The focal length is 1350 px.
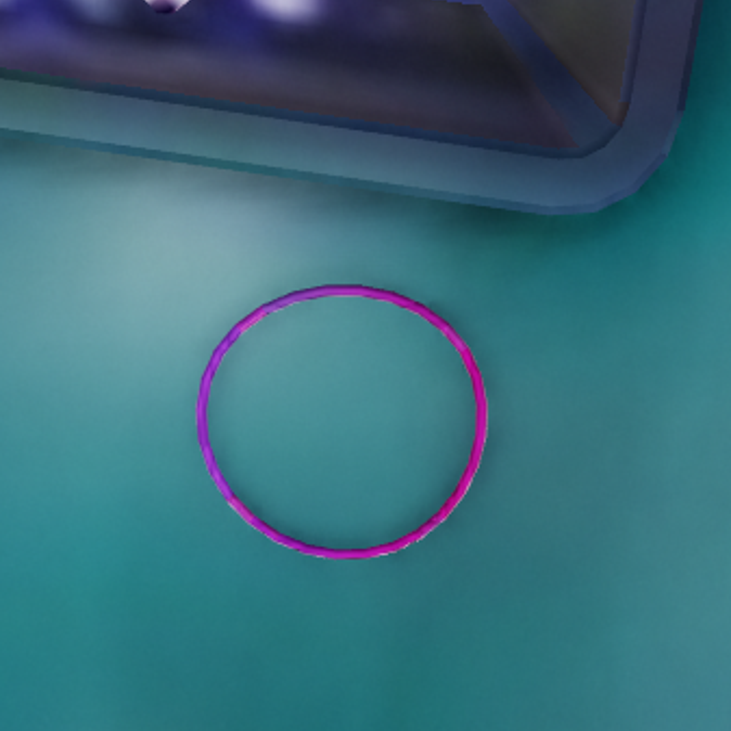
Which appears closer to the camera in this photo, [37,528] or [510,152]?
[510,152]

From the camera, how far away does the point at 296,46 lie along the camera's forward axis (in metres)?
0.140

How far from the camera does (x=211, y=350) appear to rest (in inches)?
6.22

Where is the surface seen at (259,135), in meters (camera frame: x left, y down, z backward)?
(0.011, -0.023, -0.137)

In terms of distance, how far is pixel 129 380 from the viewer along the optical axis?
0.159 metres

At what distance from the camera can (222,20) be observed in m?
0.140

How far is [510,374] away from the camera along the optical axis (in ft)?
0.519

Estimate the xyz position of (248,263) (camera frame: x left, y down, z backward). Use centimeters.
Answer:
(1.3, -1.2, -15.6)

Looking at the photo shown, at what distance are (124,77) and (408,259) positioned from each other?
0.123ft

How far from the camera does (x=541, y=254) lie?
0.155 metres

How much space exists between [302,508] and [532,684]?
0.121ft

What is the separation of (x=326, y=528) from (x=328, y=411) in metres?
0.015

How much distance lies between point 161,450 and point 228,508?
1.1 cm

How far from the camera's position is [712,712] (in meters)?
0.167

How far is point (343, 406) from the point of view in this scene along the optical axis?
159 mm

